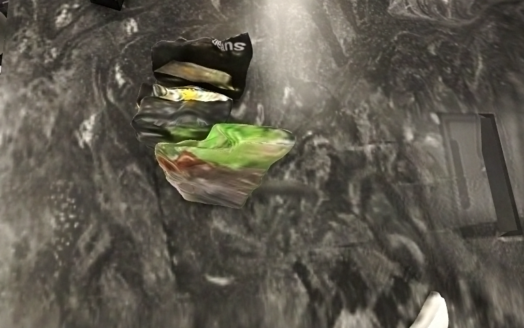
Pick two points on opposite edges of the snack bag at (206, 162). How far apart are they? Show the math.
Real size ≈ 13.4 cm
Opposite edges: (157, 159), (268, 168)
Apparent size = √((268 - 157)² + (168 - 159)²) = 111 px
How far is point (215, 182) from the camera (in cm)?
49.5
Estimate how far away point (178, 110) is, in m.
0.452
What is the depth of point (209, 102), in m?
0.484
